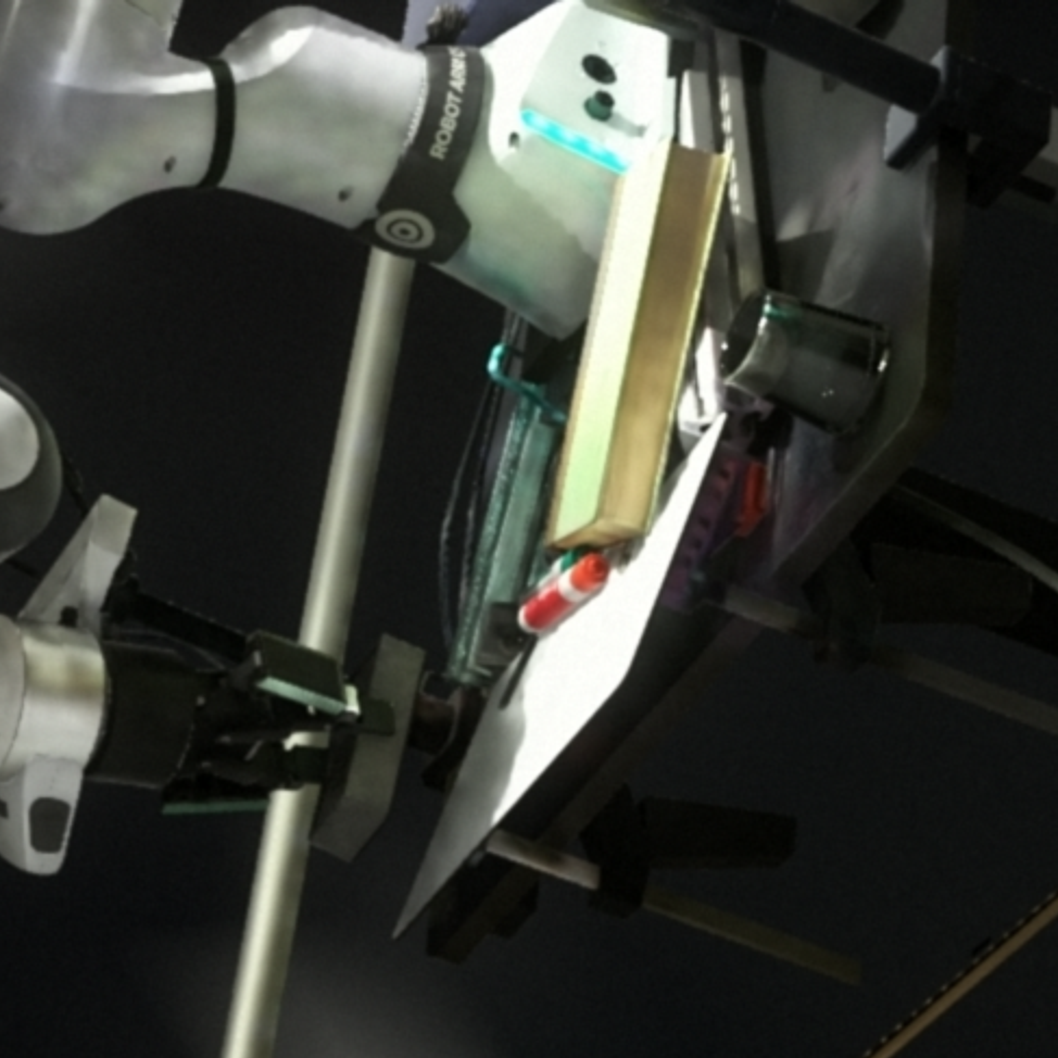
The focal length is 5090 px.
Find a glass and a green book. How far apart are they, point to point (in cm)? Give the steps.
Glass: at (809, 363), depth: about 260.9 cm
Green book: at (681, 179), depth: about 275.3 cm
Gap across the image: about 12.5 cm
Depth gap = 275.3 - 260.9 = 14.4 cm
Distance = sqrt(gap across the image^2 + depth gap^2) = sqrt(12.5^2 + 14.4^2) = 19.1 cm
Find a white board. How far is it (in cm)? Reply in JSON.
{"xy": [594, 650], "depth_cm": 271.2}
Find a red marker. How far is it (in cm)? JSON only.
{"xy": [559, 598], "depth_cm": 282.3}
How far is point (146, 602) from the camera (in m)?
3.015
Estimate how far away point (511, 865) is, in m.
2.912
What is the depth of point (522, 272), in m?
2.918
